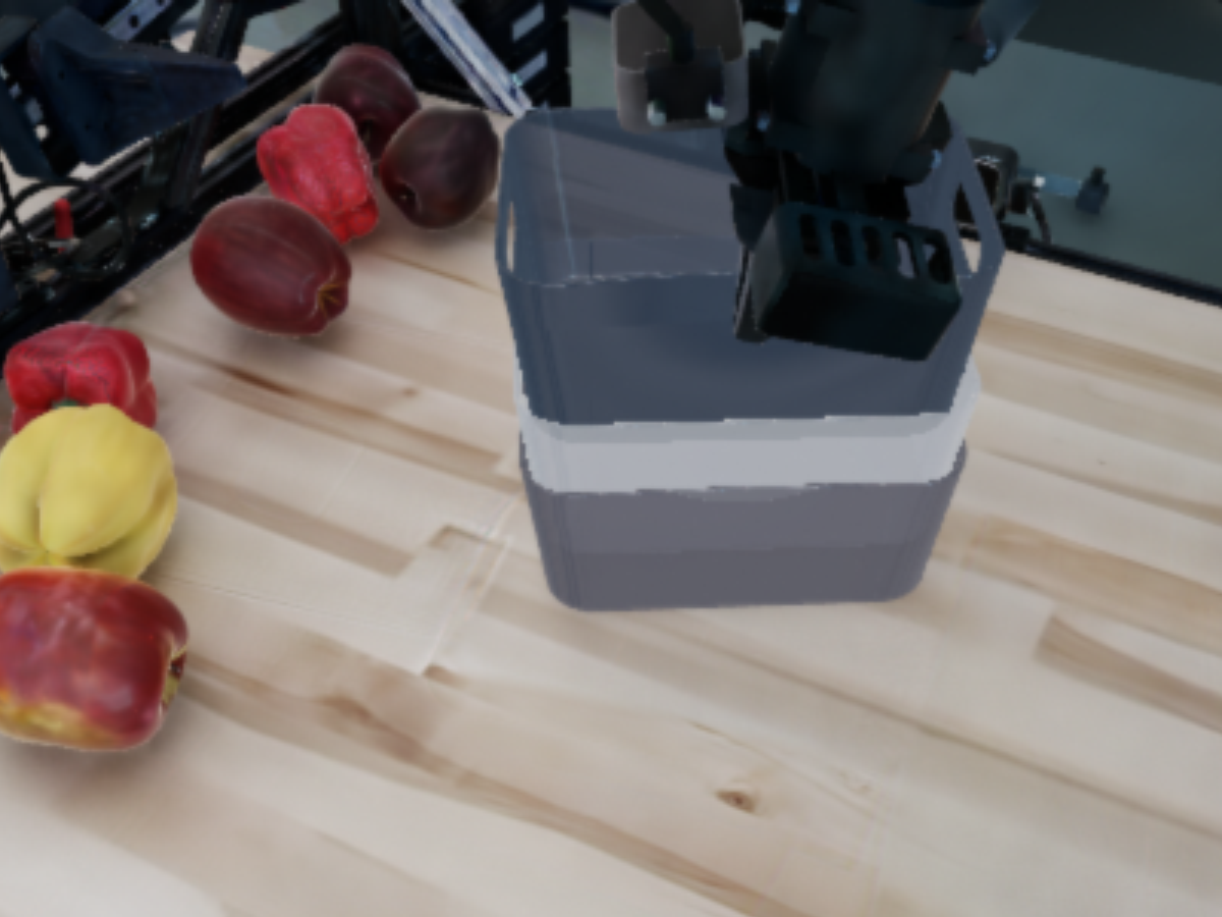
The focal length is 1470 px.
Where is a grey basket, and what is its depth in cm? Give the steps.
Position in the image: (636, 567)
Endpoints: (531, 520), (940, 526)
Span in pixels = sqrt((940 - 531)^2 + (526 - 520)^2) = 409 px
Physical span: about 18.0 cm
Distance = focal length * physical span / span in pixels = 1470 * 18.0 / 409 = 64.7 cm
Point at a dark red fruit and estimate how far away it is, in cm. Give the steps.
Position in the image: (261, 291)
Endpoints: (213, 210), (326, 323)
Span in pixels = sqrt((326 - 213)^2 + (323 - 210)^2) = 160 px
Physical span: about 8.4 cm
Distance = focal length * physical span / span in pixels = 1470 * 8.4 / 160 = 77.2 cm
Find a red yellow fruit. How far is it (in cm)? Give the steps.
Position in the image: (108, 628)
Endpoints: (55, 745), (83, 569)
Span in pixels = sqrt((83 - 55)^2 + (745 - 569)^2) = 178 px
Physical span: about 7.2 cm
Distance = focal length * physical span / span in pixels = 1470 * 7.2 / 178 = 59.5 cm
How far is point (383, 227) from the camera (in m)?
0.916
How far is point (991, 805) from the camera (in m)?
0.609
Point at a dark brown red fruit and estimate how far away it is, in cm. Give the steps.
Position in the image: (423, 154)
Endpoints: (397, 210), (488, 119)
Span in pixels = sqrt((488 - 397)^2 + (210 - 119)^2) = 129 px
Physical span: about 7.8 cm
Distance = focal length * physical span / span in pixels = 1470 * 7.8 / 129 = 88.9 cm
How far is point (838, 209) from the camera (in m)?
0.465
